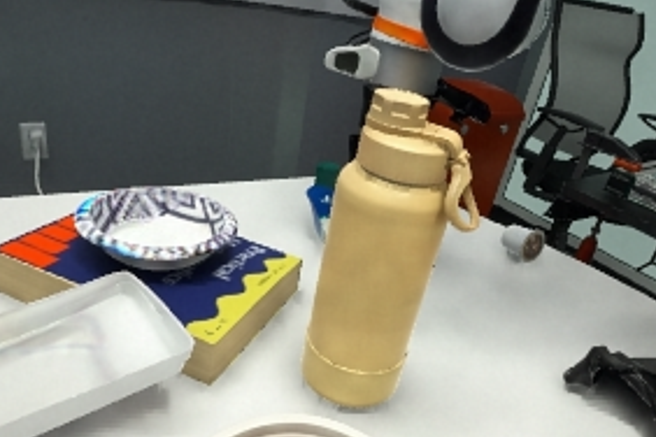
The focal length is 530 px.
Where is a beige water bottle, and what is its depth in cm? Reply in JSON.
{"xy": [343, 361], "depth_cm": 44.0}
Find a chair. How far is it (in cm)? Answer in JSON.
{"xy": [594, 31], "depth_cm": 208.6}
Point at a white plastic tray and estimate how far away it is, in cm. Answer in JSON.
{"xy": [15, 391], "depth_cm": 38.3}
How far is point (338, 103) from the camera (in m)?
2.232
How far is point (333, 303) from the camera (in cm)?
42.4
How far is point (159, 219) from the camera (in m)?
0.588
